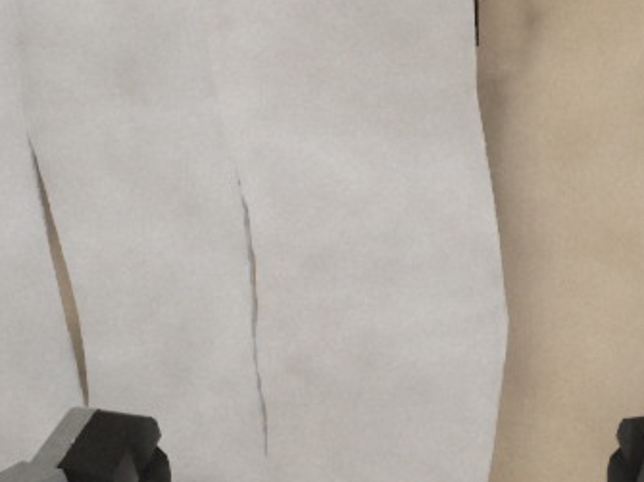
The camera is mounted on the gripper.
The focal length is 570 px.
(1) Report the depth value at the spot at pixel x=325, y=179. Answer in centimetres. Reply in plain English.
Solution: Approximately 11.9 centimetres.
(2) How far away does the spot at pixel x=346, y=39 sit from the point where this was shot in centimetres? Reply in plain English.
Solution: Roughly 10.1 centimetres.
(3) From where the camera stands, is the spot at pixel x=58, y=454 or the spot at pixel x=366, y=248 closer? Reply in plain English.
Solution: The spot at pixel x=58, y=454.
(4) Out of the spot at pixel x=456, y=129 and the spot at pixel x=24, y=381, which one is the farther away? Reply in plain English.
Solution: The spot at pixel x=24, y=381, it's more distant.
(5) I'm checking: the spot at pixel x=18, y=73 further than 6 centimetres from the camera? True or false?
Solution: true
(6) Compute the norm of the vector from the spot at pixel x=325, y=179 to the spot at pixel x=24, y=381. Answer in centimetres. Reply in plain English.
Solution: approx 12.0 centimetres
